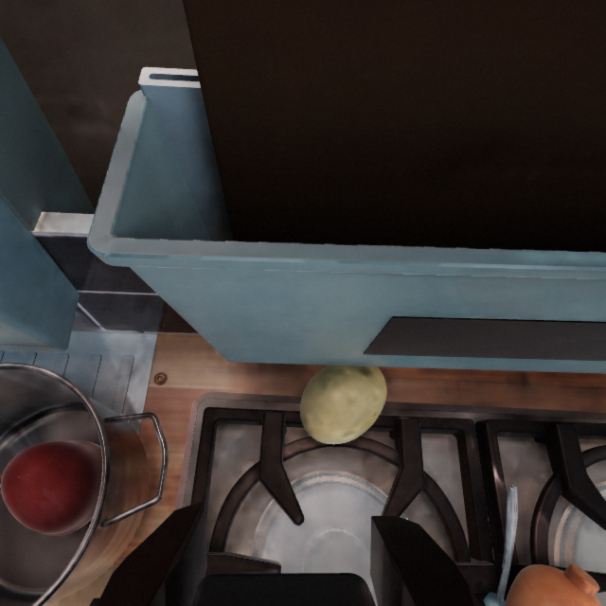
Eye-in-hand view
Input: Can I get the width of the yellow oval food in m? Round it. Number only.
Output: 0.04
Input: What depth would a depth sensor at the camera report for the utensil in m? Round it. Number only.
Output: 0.17
